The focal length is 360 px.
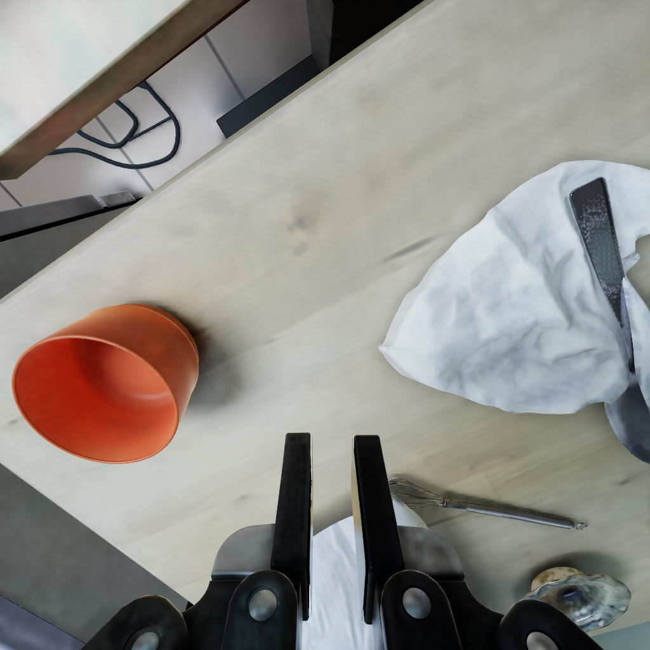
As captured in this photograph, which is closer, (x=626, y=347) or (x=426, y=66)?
(x=426, y=66)

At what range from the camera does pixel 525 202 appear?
17.0cm

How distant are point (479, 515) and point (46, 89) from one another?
15.59 inches

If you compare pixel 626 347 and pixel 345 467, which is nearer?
pixel 626 347

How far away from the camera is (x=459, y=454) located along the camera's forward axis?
247 millimetres

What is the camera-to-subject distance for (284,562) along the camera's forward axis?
6.9 cm

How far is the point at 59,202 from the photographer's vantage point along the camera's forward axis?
71.7cm

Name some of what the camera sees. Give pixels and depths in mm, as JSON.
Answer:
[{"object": "metal utensil", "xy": [529, 517], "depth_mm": 265}, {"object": "white napkin", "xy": [556, 348], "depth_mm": 201}, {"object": "orange cup", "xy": [135, 400], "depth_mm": 214}]

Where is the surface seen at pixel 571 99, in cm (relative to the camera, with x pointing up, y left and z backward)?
(9.9, -10.8, -15.6)

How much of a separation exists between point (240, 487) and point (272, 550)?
208mm

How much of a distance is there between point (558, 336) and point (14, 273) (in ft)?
2.338

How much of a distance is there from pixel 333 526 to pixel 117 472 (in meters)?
0.157

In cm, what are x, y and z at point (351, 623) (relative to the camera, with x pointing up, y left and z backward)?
(-17.6, -1.6, -21.0)

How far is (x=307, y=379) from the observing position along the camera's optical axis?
0.718 ft

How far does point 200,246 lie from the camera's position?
18.3cm

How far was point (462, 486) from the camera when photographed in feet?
0.856

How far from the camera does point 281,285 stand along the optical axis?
0.192 meters

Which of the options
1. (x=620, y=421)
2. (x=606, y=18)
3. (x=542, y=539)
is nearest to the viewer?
(x=606, y=18)
